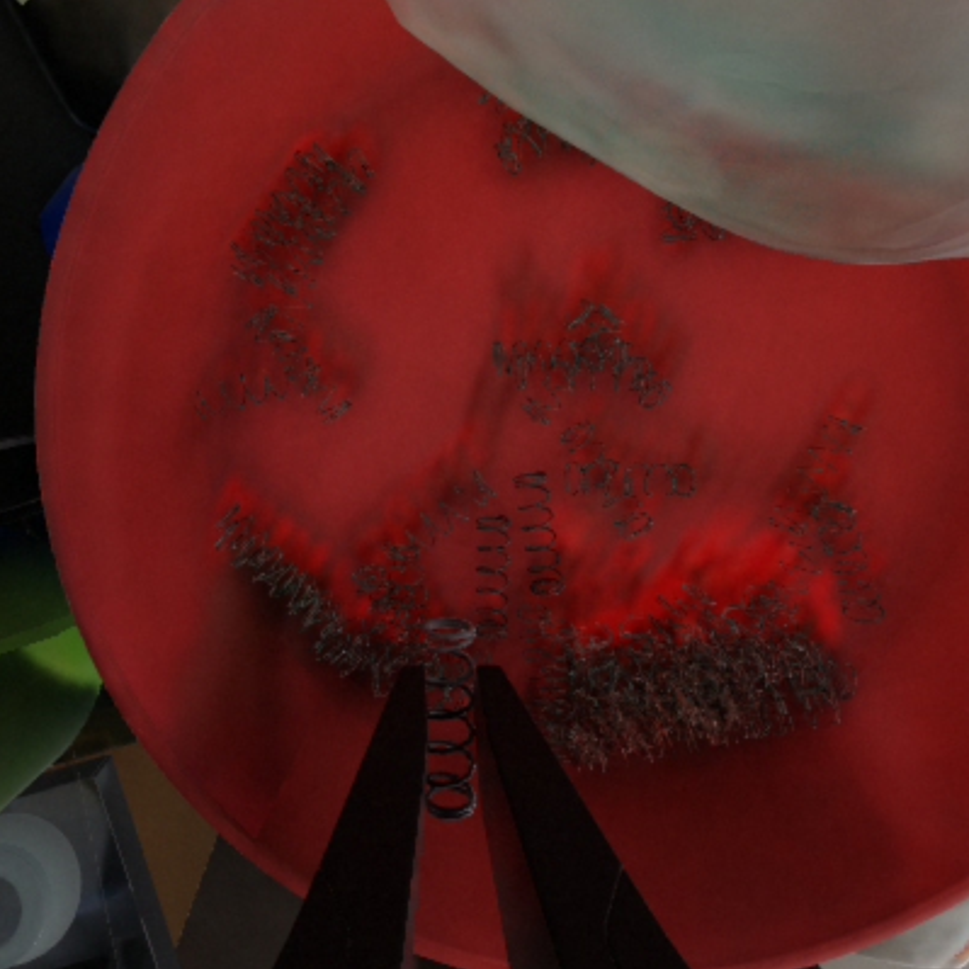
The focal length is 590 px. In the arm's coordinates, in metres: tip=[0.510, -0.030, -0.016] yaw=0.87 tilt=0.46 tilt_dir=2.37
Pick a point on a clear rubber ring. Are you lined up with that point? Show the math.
Clear rubber ring: at (49, 877)
Going straight down, the gripper lands at: (423, 581)
Offset right in the image ≈ -0.129 m
Offset up in the image ≈ -0.123 m
Image right, in the arm's axes = (cos(yaw), sin(yaw)) = (cos(0.87), sin(0.87)) = (0.645, 0.764)
Image up, in the arm's axes = (-sin(yaw), cos(yaw)) = (-0.764, 0.645)
Move = offset right × image right + offset up × image up = -0.129 × (0.645, 0.764) + (-0.123) × (-0.764, 0.645) = (0.011, -0.178) m
Target = tip + move = (0.510, -0.030) + (0.011, -0.178) = (0.521, -0.208) m
Distance to move = √(0.011² + (-0.178)²) = 0.178 m
Lined up (within 0.02 m)? 0.178 ≥ 0.02, so no
